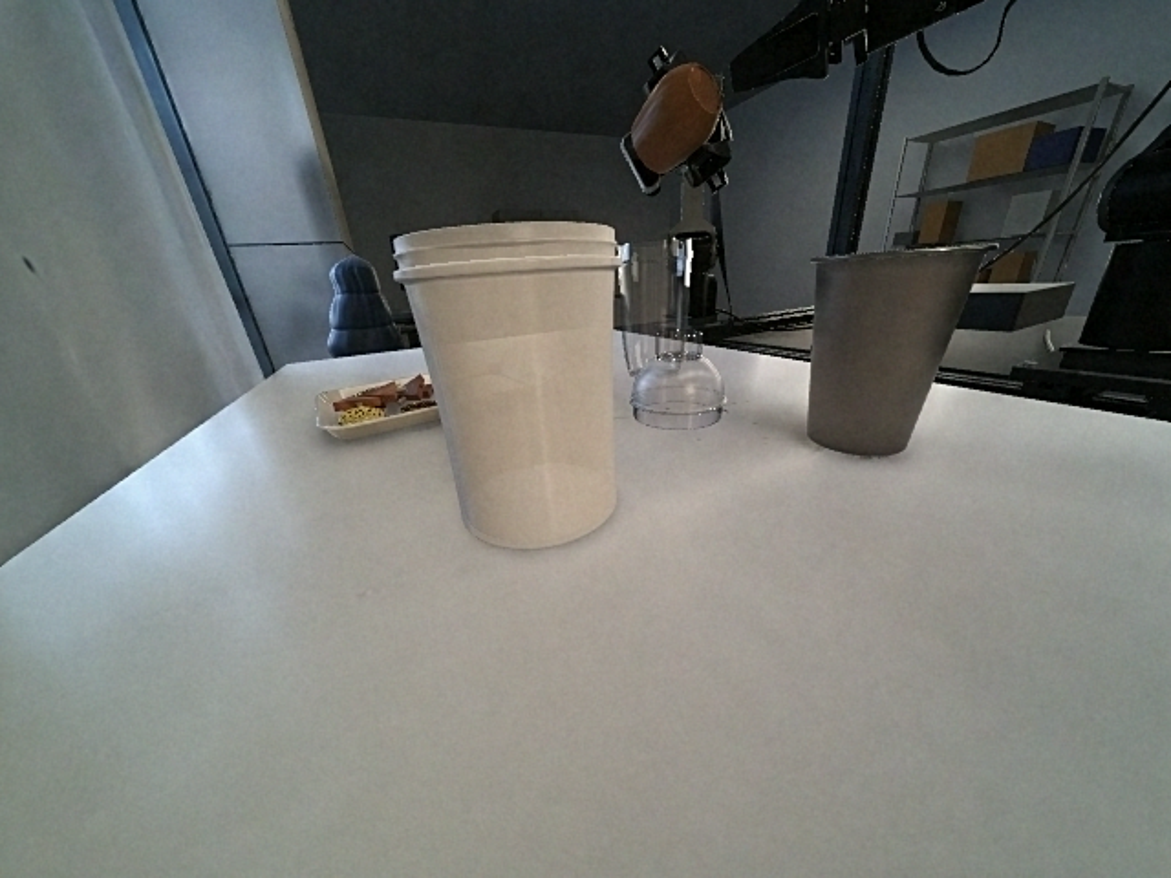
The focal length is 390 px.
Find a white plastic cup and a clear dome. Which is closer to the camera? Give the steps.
White plastic cup: at (513, 385), depth: about 15.6 cm
Clear dome: at (681, 394), depth: about 31.2 cm
Compare the depths: 15.6 < 31.2
Closer to the camera: white plastic cup
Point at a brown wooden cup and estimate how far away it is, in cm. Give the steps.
Position in the image: (694, 97)
Edge pixels: (651, 92), (703, 144)
Apparent size = sqrt((703 - 651)^2 + (144 - 92)^2) = 74 px
Real size: about 7.4 cm
Distance from the camera = focal length * real size / apparent size = 390 * 7.4 / 74 = 39.0 cm
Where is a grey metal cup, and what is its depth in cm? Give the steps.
Position in the image: (857, 319)
Edge pixels: (899, 453), (904, 250)
Apparent size = sqrt((904 - 899)^2 + (453 - 250)^2) = 203 px
Real size: about 12.6 cm
Distance from the camera = focal length * real size / apparent size = 390 * 12.6 / 203 = 24.2 cm
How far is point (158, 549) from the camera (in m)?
0.213
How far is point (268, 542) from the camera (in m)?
0.212
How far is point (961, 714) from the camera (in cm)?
11.1
